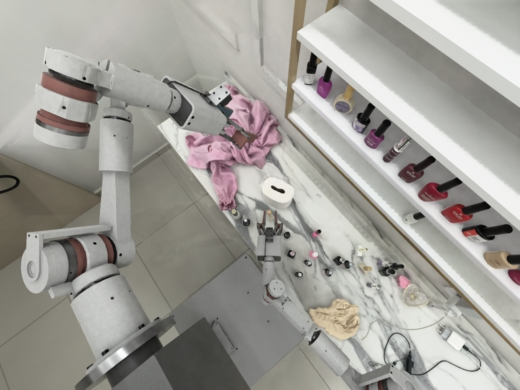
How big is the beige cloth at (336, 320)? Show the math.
Real size ~ 14.9 cm
Edge pixels: (320, 327), (357, 312)
Size in the image = sqrt((357 - 320)**2 + (327 - 312)**2) = 40 px
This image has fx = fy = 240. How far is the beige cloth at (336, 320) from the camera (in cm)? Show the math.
Distance = focal length * real size / size in the image = 240 * 14.9 / 40 = 89.4 cm
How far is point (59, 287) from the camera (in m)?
0.409
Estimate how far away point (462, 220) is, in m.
0.430
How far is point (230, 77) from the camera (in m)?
1.169
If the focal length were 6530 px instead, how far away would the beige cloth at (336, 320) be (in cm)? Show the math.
Distance = focal length * real size / size in the image = 6530 * 14.9 / 40 = 2432.4 cm
